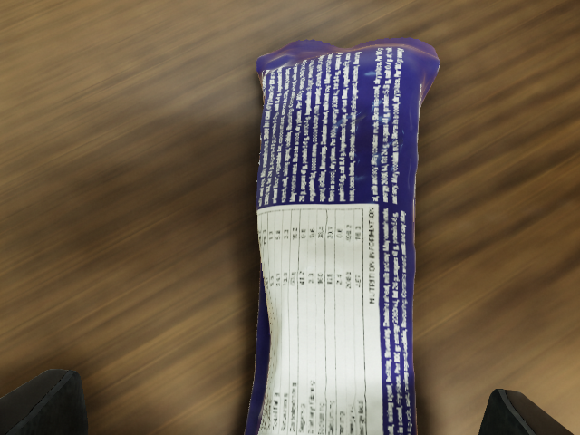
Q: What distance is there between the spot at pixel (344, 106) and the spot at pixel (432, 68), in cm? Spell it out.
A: two centimetres
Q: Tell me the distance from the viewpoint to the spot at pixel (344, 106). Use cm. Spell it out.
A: twelve centimetres
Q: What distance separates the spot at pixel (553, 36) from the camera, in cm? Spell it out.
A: fifteen centimetres
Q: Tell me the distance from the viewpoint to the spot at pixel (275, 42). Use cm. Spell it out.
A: fifteen centimetres
